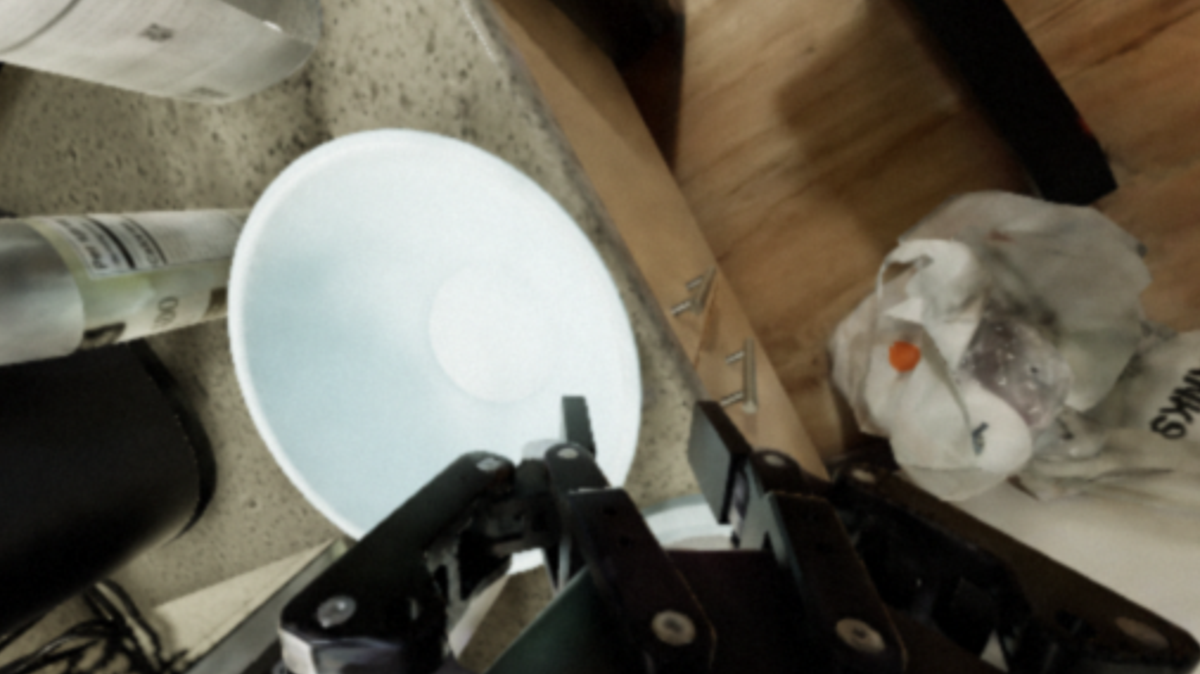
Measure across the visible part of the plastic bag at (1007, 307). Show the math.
Physical span: about 41.8 cm
Endpoints: (903, 472), (1072, 206)
Span in the image = sqrt((1072 - 903)^2 + (472 - 206)^2) = 315 px
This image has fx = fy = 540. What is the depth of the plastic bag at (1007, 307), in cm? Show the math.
Distance = focal length * physical span / span in the image = 540 * 41.8 / 315 = 71.7 cm
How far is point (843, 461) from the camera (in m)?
1.071
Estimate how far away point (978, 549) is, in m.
0.098
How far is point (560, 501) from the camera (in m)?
0.107
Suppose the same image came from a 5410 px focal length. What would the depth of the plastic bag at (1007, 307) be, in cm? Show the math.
Distance = focal length * physical span / span in the image = 5410 * 41.8 / 315 = 717.9 cm
